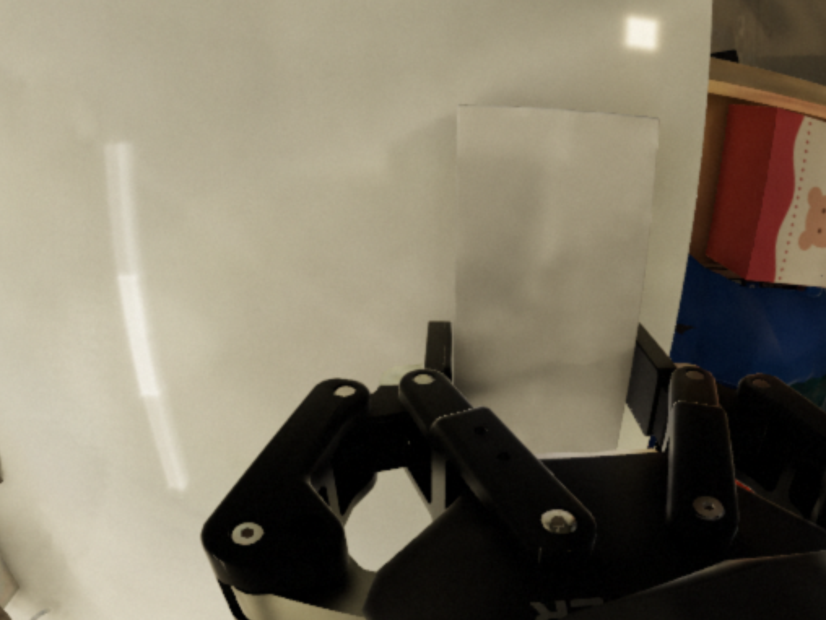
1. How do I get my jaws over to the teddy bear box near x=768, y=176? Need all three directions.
7.8 in to the right, 1.8 in up and 6.5 in forward
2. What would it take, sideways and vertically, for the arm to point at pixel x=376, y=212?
2.2 in to the left and 1.5 in up
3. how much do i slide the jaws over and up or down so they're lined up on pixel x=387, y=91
1.9 in to the left and 3.3 in up
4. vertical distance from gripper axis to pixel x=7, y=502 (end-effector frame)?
5.4 in down
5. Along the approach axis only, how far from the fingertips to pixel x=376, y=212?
~1.3 in
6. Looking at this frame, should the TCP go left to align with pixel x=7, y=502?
Yes
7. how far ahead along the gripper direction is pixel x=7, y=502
~1.2 in
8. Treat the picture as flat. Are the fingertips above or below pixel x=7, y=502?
Above
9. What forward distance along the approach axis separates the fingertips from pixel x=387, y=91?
~1.4 in
